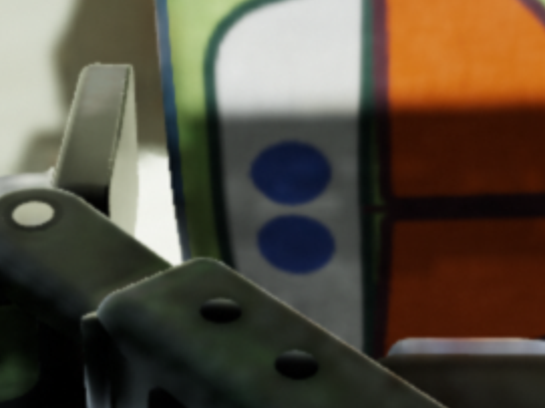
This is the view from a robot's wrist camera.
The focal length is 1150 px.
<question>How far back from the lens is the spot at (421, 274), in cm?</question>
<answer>14.5 cm</answer>
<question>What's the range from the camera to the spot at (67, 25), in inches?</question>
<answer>8.2 in</answer>
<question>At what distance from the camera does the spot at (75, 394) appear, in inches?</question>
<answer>4.8 in</answer>
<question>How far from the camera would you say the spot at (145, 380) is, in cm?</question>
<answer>9.5 cm</answer>
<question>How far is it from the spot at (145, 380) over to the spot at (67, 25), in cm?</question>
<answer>12.7 cm</answer>
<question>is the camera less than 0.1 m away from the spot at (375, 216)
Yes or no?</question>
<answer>no</answer>
